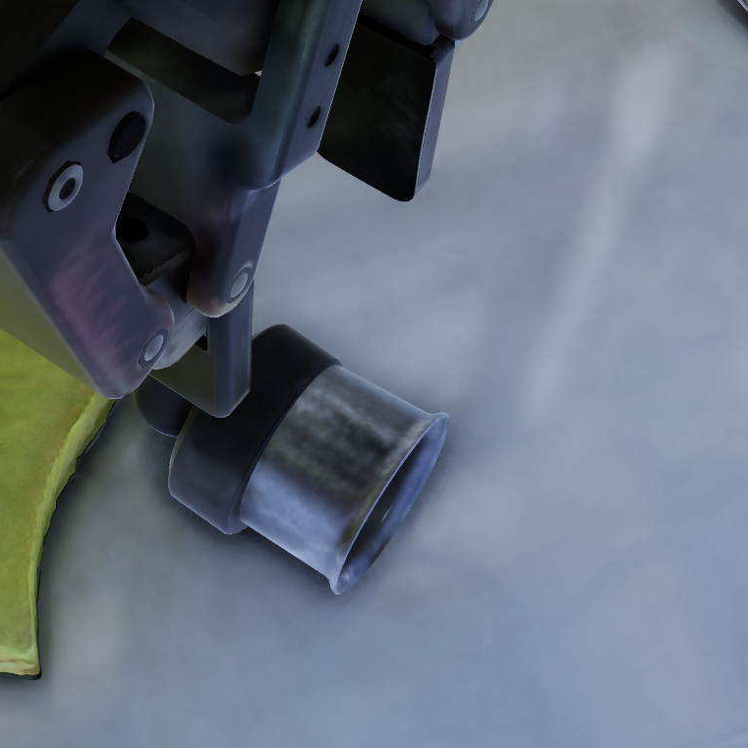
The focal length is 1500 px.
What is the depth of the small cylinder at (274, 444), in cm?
30.0
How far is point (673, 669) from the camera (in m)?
0.310
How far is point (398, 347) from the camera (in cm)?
34.1
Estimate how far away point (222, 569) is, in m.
0.314
